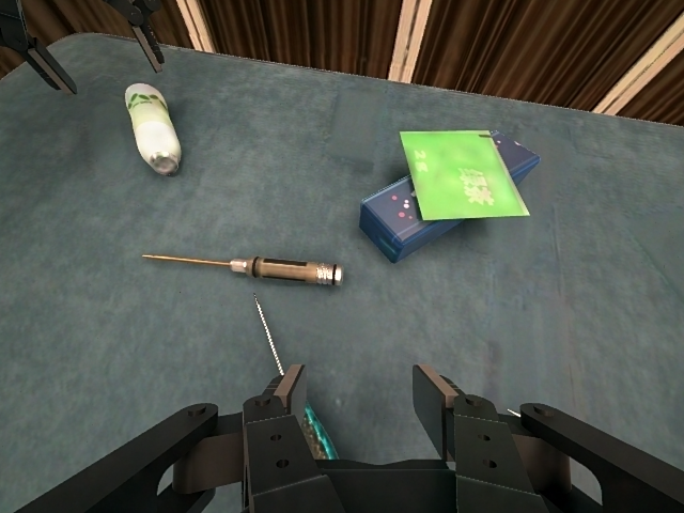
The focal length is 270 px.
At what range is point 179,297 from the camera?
22.5 cm

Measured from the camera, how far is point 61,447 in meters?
0.18

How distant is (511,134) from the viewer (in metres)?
0.31

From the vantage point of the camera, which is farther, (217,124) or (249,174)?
(217,124)

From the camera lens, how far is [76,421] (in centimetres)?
18.7

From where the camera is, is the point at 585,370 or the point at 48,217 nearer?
the point at 585,370

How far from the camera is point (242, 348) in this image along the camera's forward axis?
208 mm

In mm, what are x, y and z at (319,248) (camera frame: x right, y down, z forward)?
(-21, -7, 246)

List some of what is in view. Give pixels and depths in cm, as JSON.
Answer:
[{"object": "bronze-grey screwdriver", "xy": [294, 271], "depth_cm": 21.9}, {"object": "green packet", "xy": [459, 188], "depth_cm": 21.9}, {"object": "dark blue box", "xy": [371, 231], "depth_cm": 23.7}]

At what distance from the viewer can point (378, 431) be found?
0.607 feet

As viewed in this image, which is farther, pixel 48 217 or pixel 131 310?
pixel 48 217

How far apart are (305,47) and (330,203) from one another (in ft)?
1.95

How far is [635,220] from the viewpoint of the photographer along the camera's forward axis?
261 millimetres

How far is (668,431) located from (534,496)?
25.6 cm

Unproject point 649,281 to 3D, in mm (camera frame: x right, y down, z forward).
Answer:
(264, 22, 234)

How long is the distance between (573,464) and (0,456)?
375 mm

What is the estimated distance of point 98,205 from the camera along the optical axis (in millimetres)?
266

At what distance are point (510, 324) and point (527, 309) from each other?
21 mm
